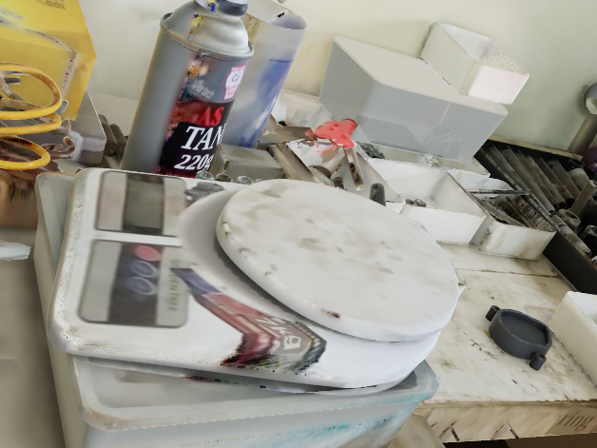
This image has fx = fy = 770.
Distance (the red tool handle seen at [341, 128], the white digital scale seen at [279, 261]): 37.9 cm
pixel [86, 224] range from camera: 45.2 cm
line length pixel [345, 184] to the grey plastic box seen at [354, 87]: 10.4 cm
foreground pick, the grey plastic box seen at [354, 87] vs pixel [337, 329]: pixel [337, 329]
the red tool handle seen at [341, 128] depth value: 79.7 cm
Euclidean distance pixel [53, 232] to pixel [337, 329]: 18.1 cm
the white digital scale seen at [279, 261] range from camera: 44.2 cm
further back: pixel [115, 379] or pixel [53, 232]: pixel [53, 232]
